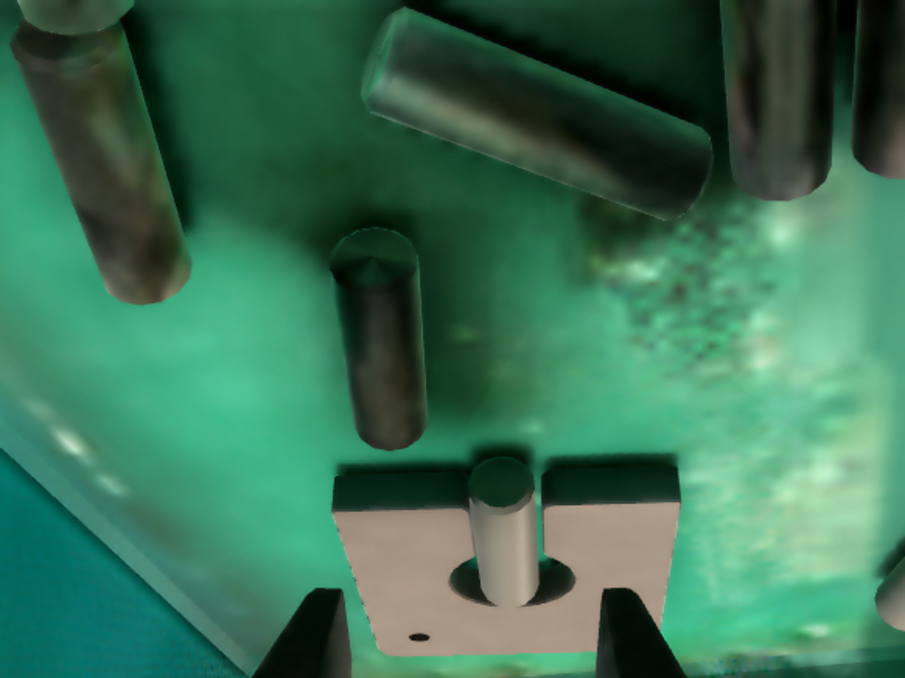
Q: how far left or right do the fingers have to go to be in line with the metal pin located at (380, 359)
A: left: 1 cm
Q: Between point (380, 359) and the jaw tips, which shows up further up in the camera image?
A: point (380, 359)
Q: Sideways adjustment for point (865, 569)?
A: right: 7 cm
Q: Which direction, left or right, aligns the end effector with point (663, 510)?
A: right
